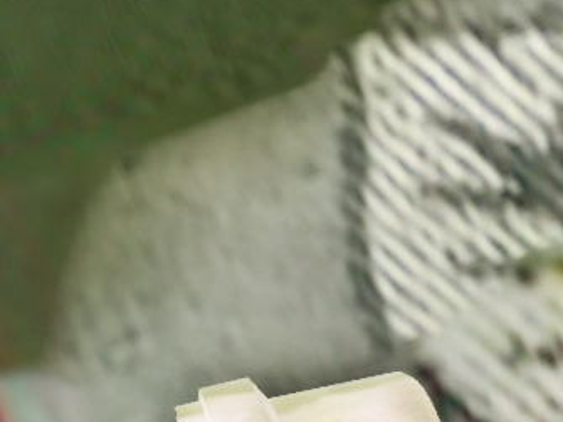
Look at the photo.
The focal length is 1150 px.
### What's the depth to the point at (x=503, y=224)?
The scene depth at the point at (x=503, y=224) is 12.6 centimeters.

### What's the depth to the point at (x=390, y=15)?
The scene depth at the point at (x=390, y=15) is 12.5 centimeters.

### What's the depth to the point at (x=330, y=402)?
The scene depth at the point at (x=330, y=402) is 11.1 centimeters.

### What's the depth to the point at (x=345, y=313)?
The scene depth at the point at (x=345, y=313) is 12.7 centimeters.

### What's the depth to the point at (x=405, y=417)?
The scene depth at the point at (x=405, y=417) is 10.8 centimeters.

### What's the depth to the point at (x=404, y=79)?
The scene depth at the point at (x=404, y=79) is 12.6 centimeters.

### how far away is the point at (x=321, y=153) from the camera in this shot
The camera sees the point at (x=321, y=153) at a depth of 12.6 centimeters.

